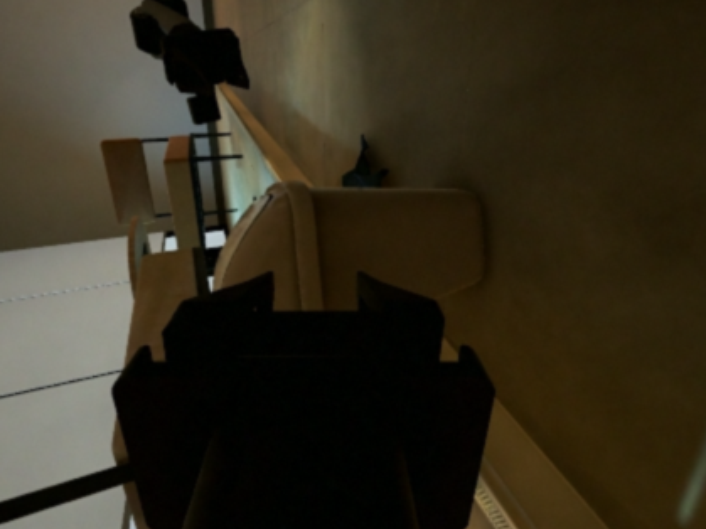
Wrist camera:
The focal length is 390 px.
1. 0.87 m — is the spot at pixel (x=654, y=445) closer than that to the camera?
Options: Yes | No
Yes
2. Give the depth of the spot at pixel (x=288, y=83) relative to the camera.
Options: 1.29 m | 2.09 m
1.29 m
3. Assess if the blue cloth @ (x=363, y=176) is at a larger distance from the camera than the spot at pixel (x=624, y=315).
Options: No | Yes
Yes
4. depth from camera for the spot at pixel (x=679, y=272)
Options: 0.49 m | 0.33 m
0.33 m
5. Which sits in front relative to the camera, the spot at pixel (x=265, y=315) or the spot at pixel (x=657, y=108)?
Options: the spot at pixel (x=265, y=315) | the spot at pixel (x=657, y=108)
the spot at pixel (x=265, y=315)
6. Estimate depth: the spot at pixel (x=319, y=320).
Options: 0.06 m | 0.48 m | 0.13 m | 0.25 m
0.13 m
